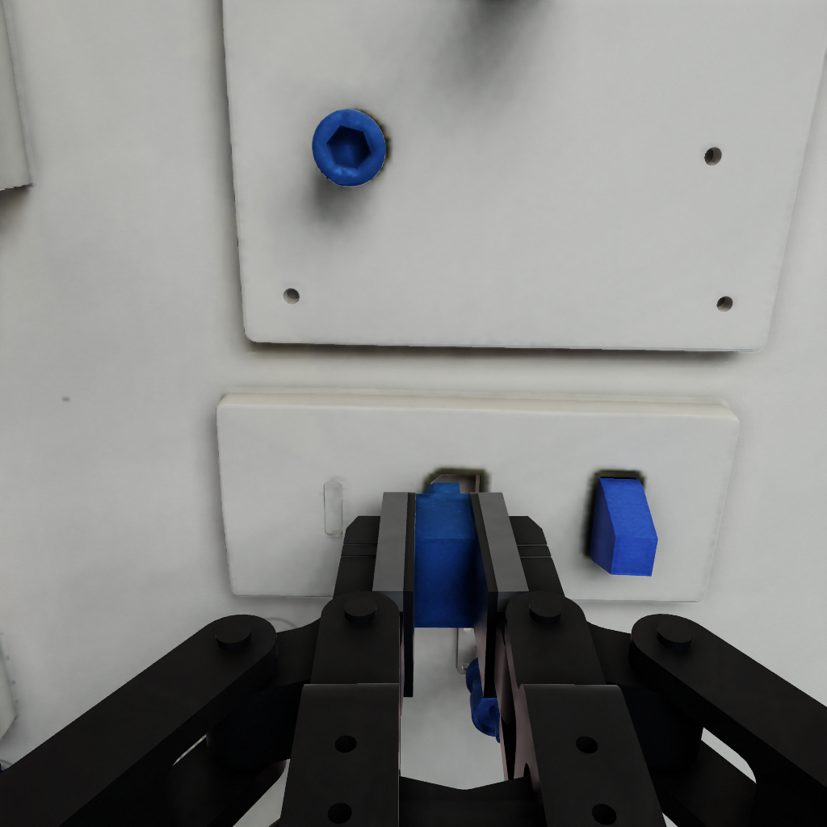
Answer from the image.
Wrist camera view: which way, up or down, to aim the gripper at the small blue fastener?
up

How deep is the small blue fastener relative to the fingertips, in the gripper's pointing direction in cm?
0.9

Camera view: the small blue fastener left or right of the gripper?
left

